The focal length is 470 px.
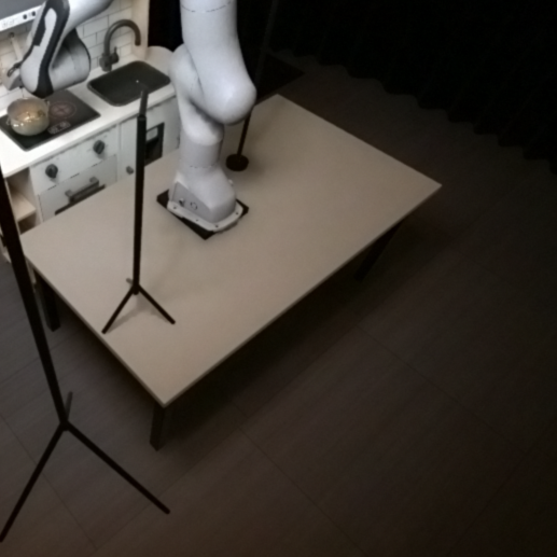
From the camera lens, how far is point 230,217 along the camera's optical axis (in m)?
1.35

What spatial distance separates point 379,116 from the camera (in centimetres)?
272.8

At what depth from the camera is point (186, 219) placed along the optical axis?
4.314 feet

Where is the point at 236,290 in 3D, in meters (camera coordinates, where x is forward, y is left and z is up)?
(1.229, 0.128, -0.038)

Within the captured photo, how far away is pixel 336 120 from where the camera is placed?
103.97 inches

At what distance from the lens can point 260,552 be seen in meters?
1.24

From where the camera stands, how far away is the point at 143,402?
4.608 feet

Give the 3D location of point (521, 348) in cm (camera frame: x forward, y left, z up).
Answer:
(195.4, -74.4, -26.6)

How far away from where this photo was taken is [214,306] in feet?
3.87

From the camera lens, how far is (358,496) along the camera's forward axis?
1.43 m

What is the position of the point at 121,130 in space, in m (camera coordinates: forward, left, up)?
(1.430, 0.503, 0.456)

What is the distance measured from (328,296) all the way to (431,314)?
14.07 inches

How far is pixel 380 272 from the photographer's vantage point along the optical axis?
2033 millimetres
